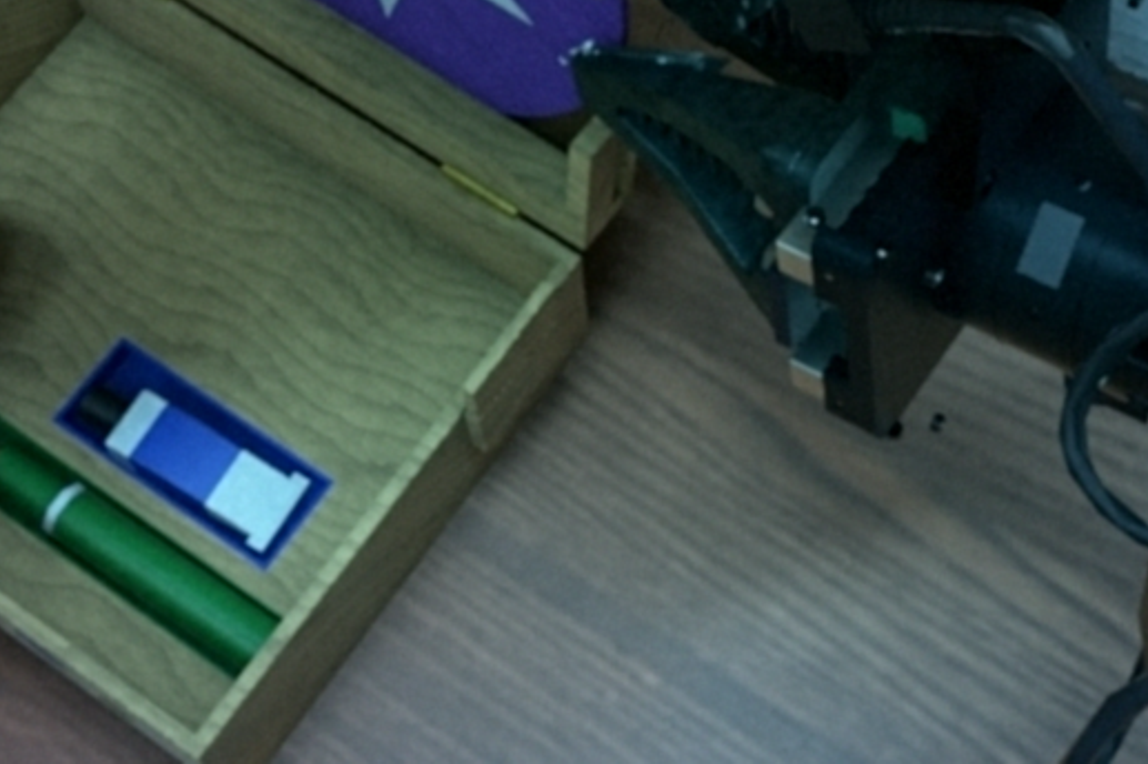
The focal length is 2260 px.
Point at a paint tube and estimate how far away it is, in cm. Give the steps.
Pixel: (205, 478)
Opposite edges: (88, 390), (285, 517)
Span in pixels = √((285 − 88)² + (517 − 390)²) = 234 px
Physical span ≈ 6.4 cm
Distance = focal length × physical span / span in pixels = 2260 × 6.4 / 234 = 61.8 cm
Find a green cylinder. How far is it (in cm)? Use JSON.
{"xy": [156, 578], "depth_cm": 57.5}
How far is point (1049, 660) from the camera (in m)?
0.58
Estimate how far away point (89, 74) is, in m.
0.65
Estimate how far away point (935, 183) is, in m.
0.45
